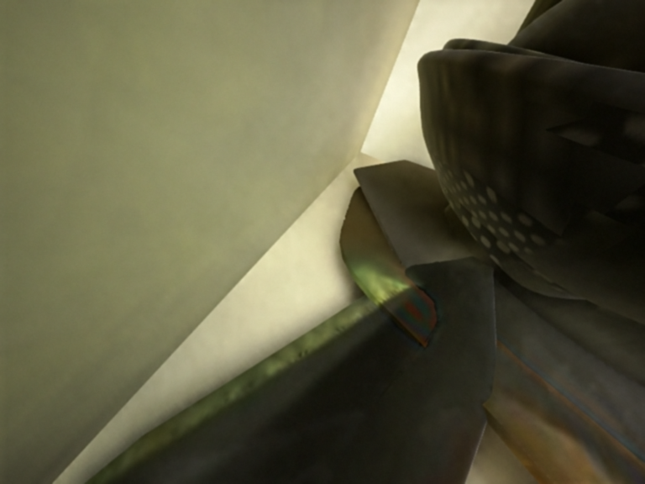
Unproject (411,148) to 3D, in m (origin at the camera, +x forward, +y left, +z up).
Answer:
(0.244, -0.106, 0.111)

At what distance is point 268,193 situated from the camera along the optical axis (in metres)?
0.07

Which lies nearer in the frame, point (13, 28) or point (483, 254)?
point (13, 28)

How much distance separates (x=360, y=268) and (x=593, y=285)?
0.06m

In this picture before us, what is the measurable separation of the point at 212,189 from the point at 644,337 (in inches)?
5.24

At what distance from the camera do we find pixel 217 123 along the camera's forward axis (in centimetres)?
3.5

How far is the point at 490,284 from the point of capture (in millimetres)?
81

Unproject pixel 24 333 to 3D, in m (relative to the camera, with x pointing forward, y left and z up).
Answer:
(0.023, 0.033, -0.010)

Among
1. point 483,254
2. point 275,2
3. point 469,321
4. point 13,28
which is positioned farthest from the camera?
point 483,254

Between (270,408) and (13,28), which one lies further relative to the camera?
(270,408)

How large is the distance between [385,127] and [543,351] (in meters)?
0.24

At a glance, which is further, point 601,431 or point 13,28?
point 601,431

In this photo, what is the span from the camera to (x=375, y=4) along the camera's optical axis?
82 millimetres

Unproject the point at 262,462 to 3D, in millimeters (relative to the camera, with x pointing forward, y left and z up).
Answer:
(35, 10, -37)

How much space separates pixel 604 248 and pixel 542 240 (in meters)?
0.01

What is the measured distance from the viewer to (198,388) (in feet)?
0.16

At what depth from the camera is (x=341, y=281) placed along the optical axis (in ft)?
0.29

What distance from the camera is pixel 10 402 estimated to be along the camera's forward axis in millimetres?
24

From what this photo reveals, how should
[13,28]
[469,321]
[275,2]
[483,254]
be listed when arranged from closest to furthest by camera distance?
1. [13,28]
2. [275,2]
3. [469,321]
4. [483,254]

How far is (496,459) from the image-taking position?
56mm

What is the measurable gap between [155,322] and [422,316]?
68 millimetres

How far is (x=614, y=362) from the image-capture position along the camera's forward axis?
7.0cm

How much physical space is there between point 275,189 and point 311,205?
60 millimetres
